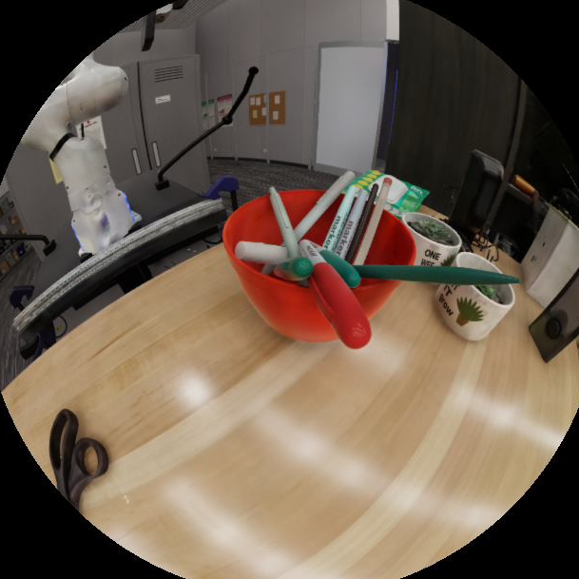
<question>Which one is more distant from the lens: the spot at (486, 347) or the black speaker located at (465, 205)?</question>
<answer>black speaker located at (465, 205)</answer>
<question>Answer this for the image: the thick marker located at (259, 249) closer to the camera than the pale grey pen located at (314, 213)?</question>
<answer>yes</answer>
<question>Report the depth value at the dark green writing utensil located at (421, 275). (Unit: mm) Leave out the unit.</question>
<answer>77</answer>
